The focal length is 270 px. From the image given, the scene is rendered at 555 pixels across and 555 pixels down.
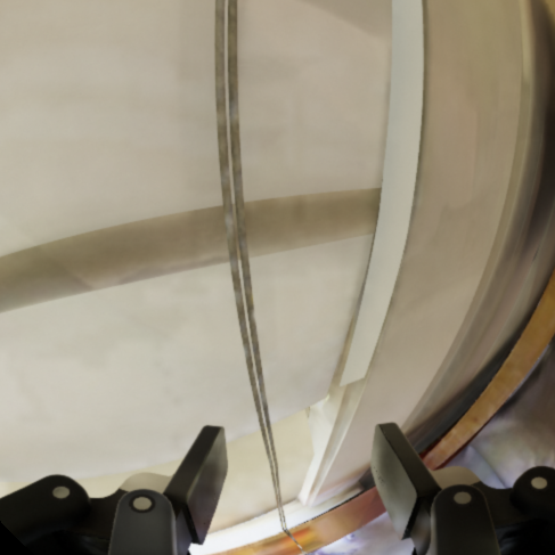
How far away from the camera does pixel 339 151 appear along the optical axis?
98mm

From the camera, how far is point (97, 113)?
5.8 centimetres

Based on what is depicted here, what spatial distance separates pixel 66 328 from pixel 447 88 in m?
0.212

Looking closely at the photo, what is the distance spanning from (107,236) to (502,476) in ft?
3.043

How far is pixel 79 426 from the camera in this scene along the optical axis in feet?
0.406

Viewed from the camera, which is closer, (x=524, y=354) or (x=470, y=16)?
(x=470, y=16)

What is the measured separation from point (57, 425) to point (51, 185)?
0.490ft

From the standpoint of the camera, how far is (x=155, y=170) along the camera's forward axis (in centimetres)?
7.7

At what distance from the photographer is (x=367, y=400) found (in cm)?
22.9

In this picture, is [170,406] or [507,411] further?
[507,411]

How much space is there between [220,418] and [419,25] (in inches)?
10.09

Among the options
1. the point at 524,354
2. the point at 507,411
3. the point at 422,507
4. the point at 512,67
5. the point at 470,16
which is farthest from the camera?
the point at 507,411

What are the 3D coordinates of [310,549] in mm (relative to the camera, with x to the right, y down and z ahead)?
(50, 516, 329)

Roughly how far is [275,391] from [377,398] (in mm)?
119

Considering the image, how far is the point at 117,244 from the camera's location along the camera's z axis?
0.084m

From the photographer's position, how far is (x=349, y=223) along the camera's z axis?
0.395 feet

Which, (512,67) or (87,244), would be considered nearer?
(87,244)

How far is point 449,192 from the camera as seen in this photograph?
0.133 metres

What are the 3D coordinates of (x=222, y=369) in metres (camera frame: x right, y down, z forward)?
(-0.031, 0.052, 0.146)

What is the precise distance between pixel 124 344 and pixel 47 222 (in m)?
0.063

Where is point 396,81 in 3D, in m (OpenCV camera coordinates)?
(0.052, -0.087, 0.091)

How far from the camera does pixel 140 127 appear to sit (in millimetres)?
67

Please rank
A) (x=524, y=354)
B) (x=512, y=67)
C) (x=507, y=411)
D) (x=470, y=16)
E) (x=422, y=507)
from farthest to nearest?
(x=507, y=411)
(x=524, y=354)
(x=512, y=67)
(x=470, y=16)
(x=422, y=507)
